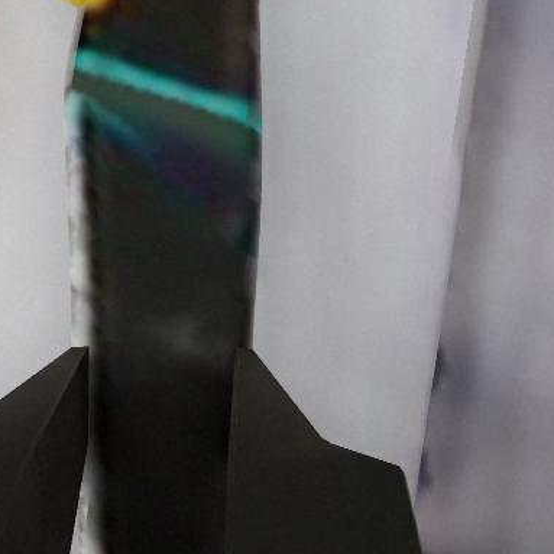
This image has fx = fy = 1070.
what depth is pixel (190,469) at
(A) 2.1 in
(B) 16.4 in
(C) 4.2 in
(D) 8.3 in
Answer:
(C) 4.2 in
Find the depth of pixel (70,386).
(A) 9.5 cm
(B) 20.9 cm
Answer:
(A) 9.5 cm
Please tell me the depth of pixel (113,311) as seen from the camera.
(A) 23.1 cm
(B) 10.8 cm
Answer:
(B) 10.8 cm
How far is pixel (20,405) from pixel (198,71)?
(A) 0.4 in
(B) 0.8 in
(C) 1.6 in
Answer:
(C) 1.6 in
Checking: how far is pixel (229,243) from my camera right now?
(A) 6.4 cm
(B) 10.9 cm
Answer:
(B) 10.9 cm
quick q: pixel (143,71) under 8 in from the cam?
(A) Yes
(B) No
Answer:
(A) Yes
